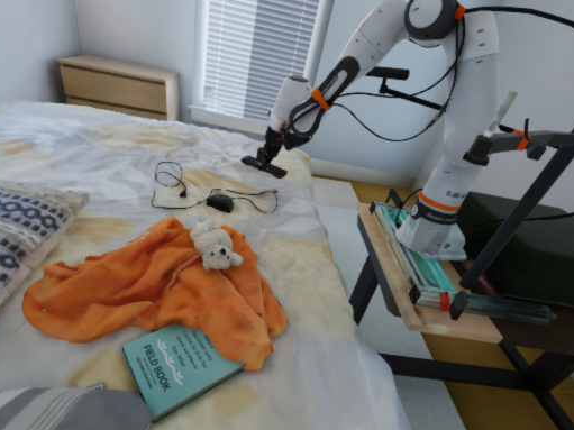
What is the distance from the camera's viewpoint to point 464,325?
0.762m

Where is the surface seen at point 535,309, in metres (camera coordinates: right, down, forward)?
(0.665, 0.257, 0.812)

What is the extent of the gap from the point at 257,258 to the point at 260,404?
40.8 centimetres

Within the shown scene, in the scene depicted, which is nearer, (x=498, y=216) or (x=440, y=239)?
(x=440, y=239)

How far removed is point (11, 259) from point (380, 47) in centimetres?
103.6

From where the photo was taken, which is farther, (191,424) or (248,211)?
(248,211)

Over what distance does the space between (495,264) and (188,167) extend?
1.173 meters

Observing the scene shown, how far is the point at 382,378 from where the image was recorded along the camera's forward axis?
0.620 meters

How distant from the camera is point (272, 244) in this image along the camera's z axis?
3.040 ft

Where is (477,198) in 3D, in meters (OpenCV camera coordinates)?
(0.669, -0.055, 1.082)

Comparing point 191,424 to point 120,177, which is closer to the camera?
point 191,424

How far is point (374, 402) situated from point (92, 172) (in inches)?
47.28

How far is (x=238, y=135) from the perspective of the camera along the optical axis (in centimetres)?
172.4

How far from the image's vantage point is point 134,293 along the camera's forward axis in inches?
24.57

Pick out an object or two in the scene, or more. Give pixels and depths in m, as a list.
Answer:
- orange blanket (222, 301): 0.628 m
- drawer (147, 91): 2.418 m
- white stuffed toy (213, 241): 0.736 m
- teal book (192, 364): 0.539 m

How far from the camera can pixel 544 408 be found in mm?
1336

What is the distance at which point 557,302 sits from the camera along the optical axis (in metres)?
0.902

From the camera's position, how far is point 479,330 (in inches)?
29.76
